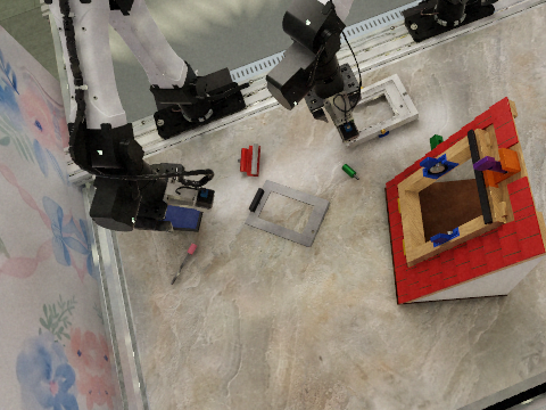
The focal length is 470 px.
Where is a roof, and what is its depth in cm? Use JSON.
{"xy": [497, 257], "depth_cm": 64.6}
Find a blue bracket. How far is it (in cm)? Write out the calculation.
Pixel: (435, 165)
Edge pixels: (422, 166), (453, 166)
Size in pixels = 453 - 422 = 31 px
Actual size ≈ 5.1 cm
Distance from the camera = focal length × actual size / size in pixels = 470 × 5.1 / 31 = 77.3 cm
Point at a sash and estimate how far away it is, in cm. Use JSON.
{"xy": [398, 101], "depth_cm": 98.3}
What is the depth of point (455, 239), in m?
0.705
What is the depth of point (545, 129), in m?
0.950
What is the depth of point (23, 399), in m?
0.649
